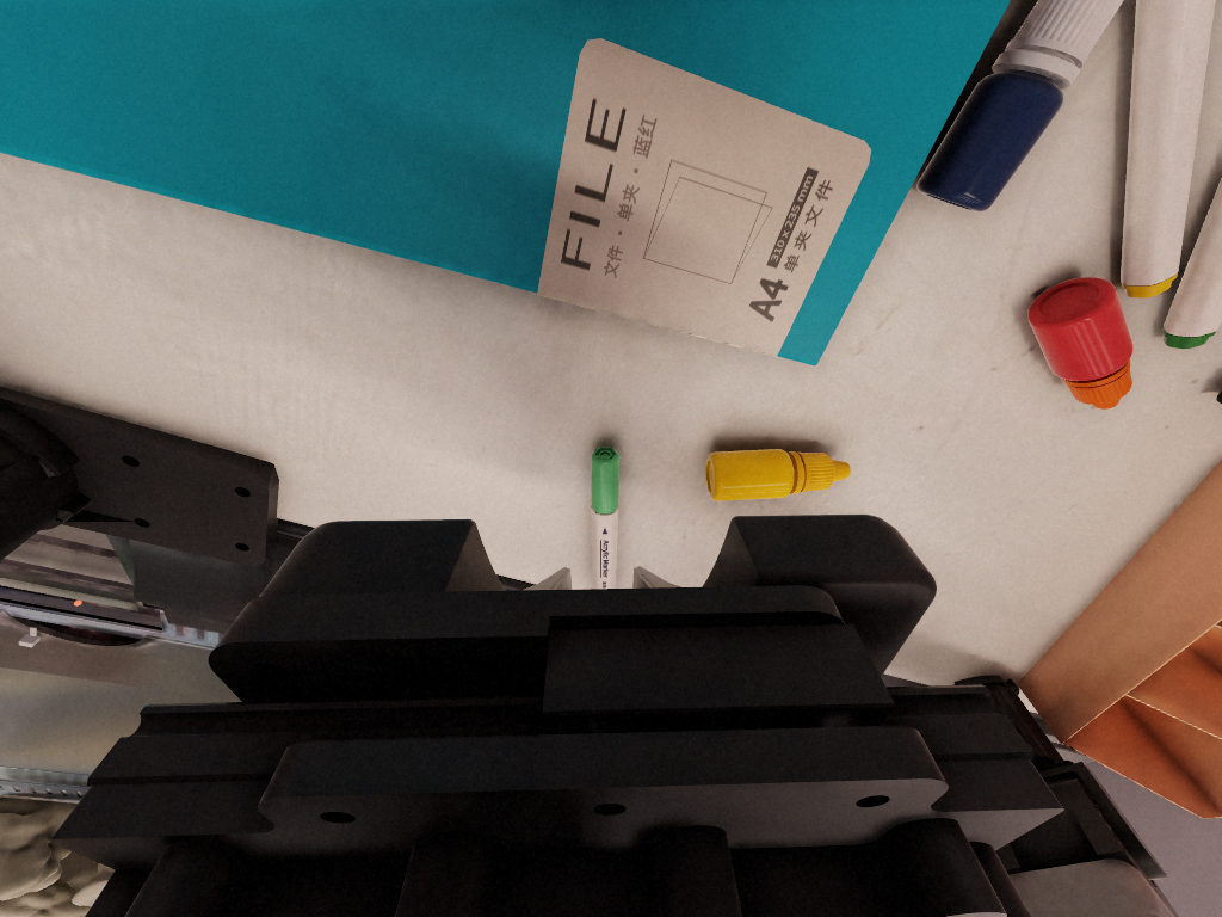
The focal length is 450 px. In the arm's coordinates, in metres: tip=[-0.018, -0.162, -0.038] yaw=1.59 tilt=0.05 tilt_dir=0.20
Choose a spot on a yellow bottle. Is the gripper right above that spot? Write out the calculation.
Yellow bottle: at (758, 468)
Where the gripper would land: (600, 494)
Offset right in the picture: about 0.065 m
Offset up in the picture: about 0.019 m
Picture right, in the arm's axes = (cos(yaw), sin(yaw)) = (cos(1.59), sin(1.59)) = (-0.019, 1.000)
Picture up, in the arm's axes = (-sin(yaw), cos(yaw)) = (-1.000, -0.019)
Move = offset right * picture right + offset up * picture up = 0.065 * (-0.019, 1.000) + 0.019 * (-1.000, -0.019) = (-0.020, 0.065) m
New position = tip + move = (-0.018, -0.162) + (-0.020, 0.065) = (-0.038, -0.097) m
Length of the move = sqrt((-0.020)^2 + 0.065^2) = 0.068 m
Lined up (within 0.02 m)? 0.068 >= 0.02, so no
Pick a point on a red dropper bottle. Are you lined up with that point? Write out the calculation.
Red dropper bottle: at (1057, 317)
Where the gripper would land: (600, 494)
Offset right in the picture: about 0.154 m
Offset up in the picture: about 0.081 m
Picture right, in the arm's axes = (cos(yaw), sin(yaw)) = (cos(1.59), sin(1.59)) = (-0.019, 1.000)
Picture up, in the arm's axes = (-sin(yaw), cos(yaw)) = (-1.000, -0.019)
Move = offset right * picture right + offset up * picture up = 0.154 * (-0.019, 1.000) + 0.081 * (-1.000, -0.019) = (-0.084, 0.152) m
New position = tip + move = (-0.018, -0.162) + (-0.084, 0.152) = (-0.102, -0.010) m
Length of the move = sqrt((-0.084)^2 + 0.152^2) = 0.174 m
Lined up (within 0.02 m)? 0.174 >= 0.02, so no
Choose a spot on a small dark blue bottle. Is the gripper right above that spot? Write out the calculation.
Small dark blue bottle: at (1016, 81)
Where the gripper would land: (600, 494)
Offset right in the picture: about 0.102 m
Offset up in the picture: about 0.141 m
Picture right, in the arm's axes = (cos(yaw), sin(yaw)) = (cos(1.59), sin(1.59)) = (-0.019, 1.000)
Picture up, in the arm's axes = (-sin(yaw), cos(yaw)) = (-1.000, -0.019)
Move = offset right * picture right + offset up * picture up = 0.102 * (-0.019, 1.000) + 0.141 * (-1.000, -0.019) = (-0.143, 0.099) m
New position = tip + move = (-0.018, -0.162) + (-0.143, 0.099) = (-0.161, -0.063) m
Length of the move = sqrt((-0.143)^2 + 0.099^2) = 0.174 m
Lined up (within 0.02 m)? 0.174 >= 0.02, so no
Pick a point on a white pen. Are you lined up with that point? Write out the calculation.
White pen: at (1153, 106)
Where the gripper would land: (600, 494)
Offset right in the picture: about 0.148 m
Offset up in the picture: about 0.137 m
Picture right, in the arm's axes = (cos(yaw), sin(yaw)) = (cos(1.59), sin(1.59)) = (-0.019, 1.000)
Picture up, in the arm's axes = (-sin(yaw), cos(yaw)) = (-1.000, -0.019)
Move = offset right * picture right + offset up * picture up = 0.148 * (-0.019, 1.000) + 0.137 * (-1.000, -0.019) = (-0.140, 0.145) m
New position = tip + move = (-0.018, -0.162) + (-0.140, 0.145) = (-0.158, -0.017) m
Length of the move = sqrt((-0.140)^2 + 0.145^2) = 0.202 m
Lined up (within 0.02 m)? 0.202 >= 0.02, so no
